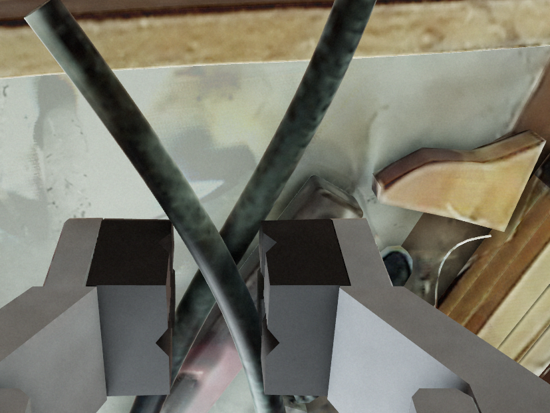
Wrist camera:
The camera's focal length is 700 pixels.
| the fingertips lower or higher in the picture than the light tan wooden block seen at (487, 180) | Lower |
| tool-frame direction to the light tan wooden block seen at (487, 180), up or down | Down |
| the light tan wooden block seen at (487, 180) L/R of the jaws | Right |
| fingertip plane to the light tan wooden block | 0.23 meters |
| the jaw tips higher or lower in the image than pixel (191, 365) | Higher |
